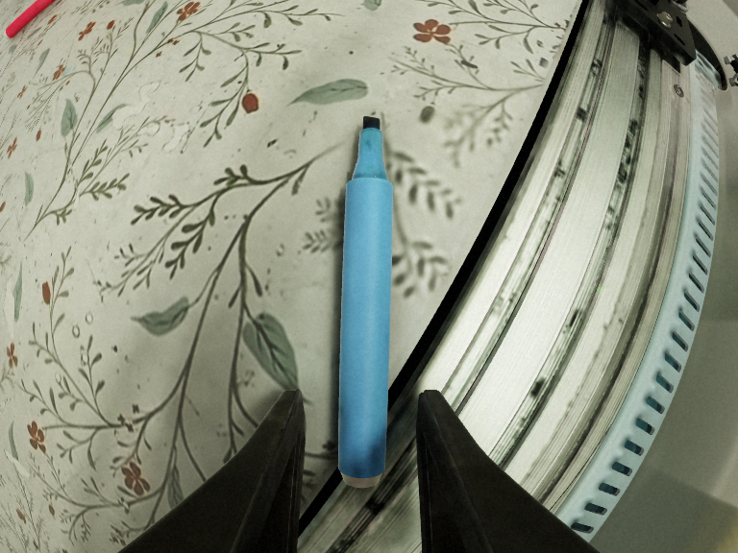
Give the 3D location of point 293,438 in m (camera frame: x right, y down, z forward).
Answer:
(-0.020, 0.043, 0.081)

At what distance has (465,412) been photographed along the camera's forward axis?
10.7 cm

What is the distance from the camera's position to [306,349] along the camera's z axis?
4.24 inches

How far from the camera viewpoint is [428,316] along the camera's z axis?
0.109 m

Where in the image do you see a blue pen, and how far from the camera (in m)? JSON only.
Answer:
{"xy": [375, 247], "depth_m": 0.096}

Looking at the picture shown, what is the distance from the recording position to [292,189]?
0.369ft

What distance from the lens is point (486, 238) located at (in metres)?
0.127

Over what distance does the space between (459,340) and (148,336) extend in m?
0.115

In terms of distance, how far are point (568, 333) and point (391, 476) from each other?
8.6 cm

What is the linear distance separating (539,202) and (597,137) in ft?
0.170

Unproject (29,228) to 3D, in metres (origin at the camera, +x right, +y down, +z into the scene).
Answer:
(-0.180, -0.025, 0.110)

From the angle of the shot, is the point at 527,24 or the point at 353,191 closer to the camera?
the point at 353,191

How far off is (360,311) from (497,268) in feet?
0.172

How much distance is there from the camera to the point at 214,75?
0.384ft

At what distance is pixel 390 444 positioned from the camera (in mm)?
105

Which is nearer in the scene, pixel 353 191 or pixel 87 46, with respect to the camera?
pixel 353 191

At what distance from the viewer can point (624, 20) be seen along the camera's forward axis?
12.9cm
